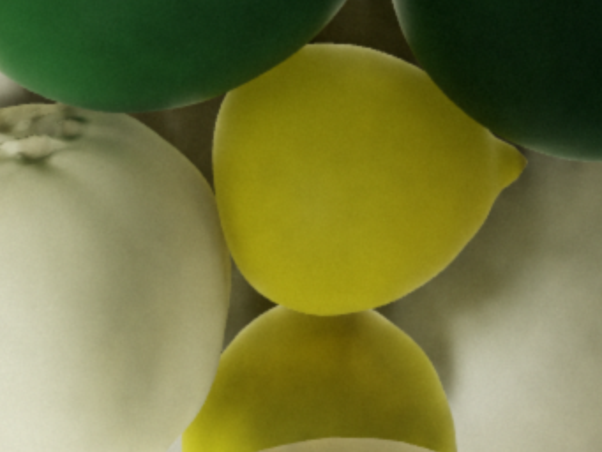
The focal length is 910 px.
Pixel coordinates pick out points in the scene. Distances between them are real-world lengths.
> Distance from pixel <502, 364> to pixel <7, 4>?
139 millimetres
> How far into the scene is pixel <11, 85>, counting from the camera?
193 millimetres
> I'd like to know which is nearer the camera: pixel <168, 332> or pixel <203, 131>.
Pixel <168, 332>
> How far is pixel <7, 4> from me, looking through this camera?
133 millimetres
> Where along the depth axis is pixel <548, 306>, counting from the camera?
210 millimetres
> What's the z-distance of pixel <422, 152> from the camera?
151 millimetres
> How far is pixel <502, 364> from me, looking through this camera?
216 millimetres
